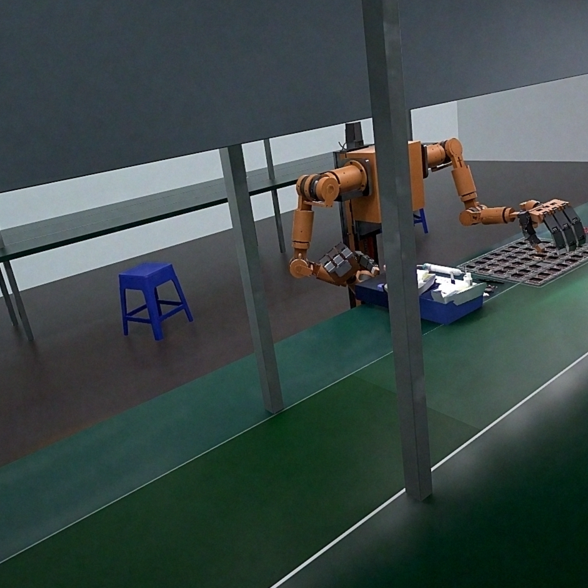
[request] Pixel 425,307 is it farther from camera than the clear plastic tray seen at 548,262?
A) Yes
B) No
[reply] B
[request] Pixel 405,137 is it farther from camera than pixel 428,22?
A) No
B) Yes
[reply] A
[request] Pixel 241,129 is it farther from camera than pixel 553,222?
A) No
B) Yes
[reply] A
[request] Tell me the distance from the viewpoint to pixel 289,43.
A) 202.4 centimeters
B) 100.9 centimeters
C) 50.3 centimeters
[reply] B
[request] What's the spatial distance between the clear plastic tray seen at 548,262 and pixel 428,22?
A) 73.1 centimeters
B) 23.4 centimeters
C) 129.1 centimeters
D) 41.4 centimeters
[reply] C
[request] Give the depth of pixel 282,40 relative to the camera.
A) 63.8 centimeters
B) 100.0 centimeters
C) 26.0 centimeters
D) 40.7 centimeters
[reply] B
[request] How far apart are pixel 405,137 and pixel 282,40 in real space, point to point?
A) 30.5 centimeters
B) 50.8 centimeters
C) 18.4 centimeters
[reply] A
